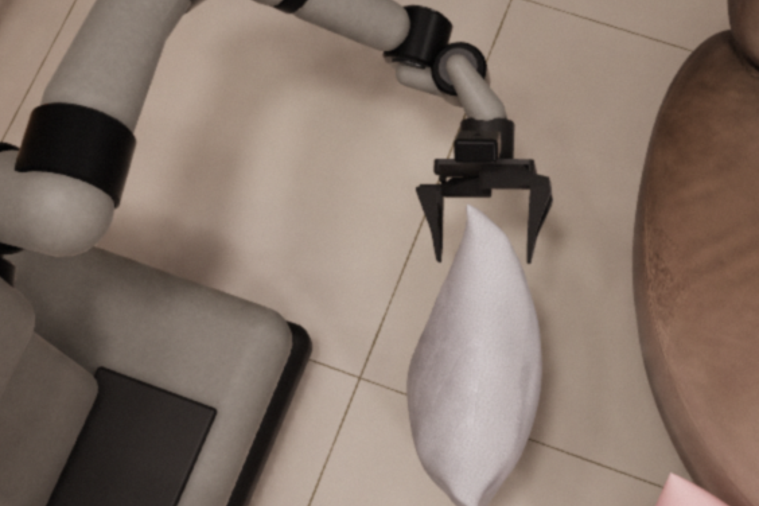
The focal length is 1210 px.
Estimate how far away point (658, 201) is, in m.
1.236
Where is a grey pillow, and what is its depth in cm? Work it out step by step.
Location: (462, 365)
Opposite edges: (437, 487), (519, 260)
Size in the image = √((519 - 437)² + (487 - 260)²) = 241 px
Real size ≈ 23.6 cm
Depth = focal length · real size / size in the image = 1210 · 23.6 / 241 = 118.5 cm
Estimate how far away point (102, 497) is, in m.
1.330
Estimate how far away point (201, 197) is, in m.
1.661
